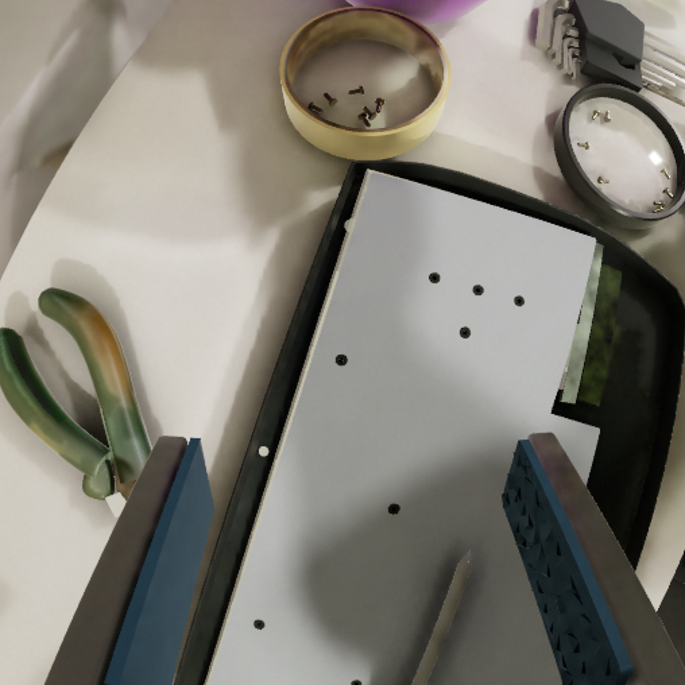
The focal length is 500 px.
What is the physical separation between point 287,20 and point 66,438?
254 millimetres

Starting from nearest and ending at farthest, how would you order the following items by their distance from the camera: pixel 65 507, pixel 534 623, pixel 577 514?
pixel 577 514 → pixel 534 623 → pixel 65 507

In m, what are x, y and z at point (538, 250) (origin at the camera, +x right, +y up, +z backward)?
(0.086, 0.039, -0.203)

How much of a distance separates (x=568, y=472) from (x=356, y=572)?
12.9 cm

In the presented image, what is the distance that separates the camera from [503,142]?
236mm

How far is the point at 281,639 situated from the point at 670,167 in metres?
0.310

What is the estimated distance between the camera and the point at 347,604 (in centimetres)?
18.4

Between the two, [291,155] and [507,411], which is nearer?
[507,411]

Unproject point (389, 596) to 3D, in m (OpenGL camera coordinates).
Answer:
(0.019, -0.104, -0.185)

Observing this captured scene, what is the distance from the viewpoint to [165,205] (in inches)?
9.11

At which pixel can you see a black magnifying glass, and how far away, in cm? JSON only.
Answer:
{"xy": [637, 119], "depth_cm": 23.2}

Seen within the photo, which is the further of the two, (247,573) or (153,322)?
(153,322)

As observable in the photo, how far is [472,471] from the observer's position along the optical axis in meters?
0.191

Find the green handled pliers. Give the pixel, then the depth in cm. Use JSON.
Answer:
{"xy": [11, 358], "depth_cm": 20.1}

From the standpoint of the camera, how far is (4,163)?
0.720 ft

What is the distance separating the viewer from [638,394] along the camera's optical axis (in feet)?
0.663

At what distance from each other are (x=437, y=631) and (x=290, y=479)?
0.278ft

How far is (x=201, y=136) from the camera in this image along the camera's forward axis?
0.236 meters

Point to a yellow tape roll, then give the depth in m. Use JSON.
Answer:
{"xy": [409, 38], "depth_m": 0.231}

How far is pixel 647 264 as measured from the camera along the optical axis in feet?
0.654
